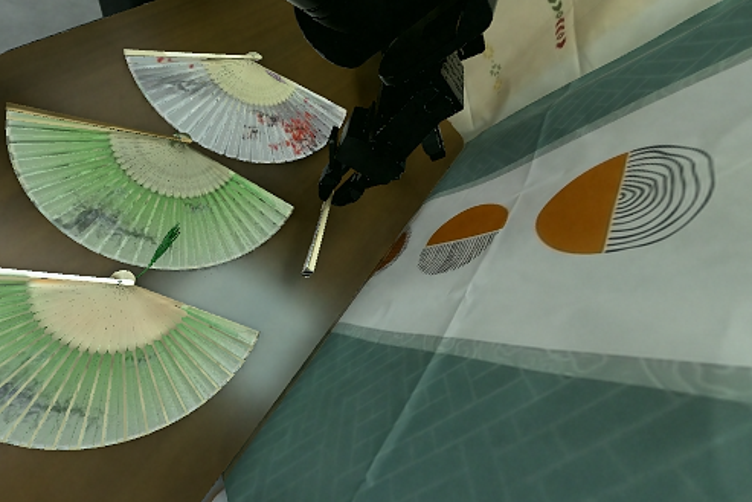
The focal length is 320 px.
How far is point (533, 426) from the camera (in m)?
0.219
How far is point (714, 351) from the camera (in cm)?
18.0
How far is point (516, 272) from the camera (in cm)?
34.4
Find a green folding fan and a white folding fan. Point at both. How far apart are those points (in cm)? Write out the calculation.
Green folding fan: at (136, 191), depth ≈ 45.2 cm
White folding fan: at (316, 246), depth ≈ 45.7 cm
Offset in the image plane ≈ 26.4 cm
Depth offset = 45.7 − 45.2 = 0.5 cm
Distance = √(offset in the image plane² + depth offset²) = √(26.4² + 0.5²) = 26.4 cm
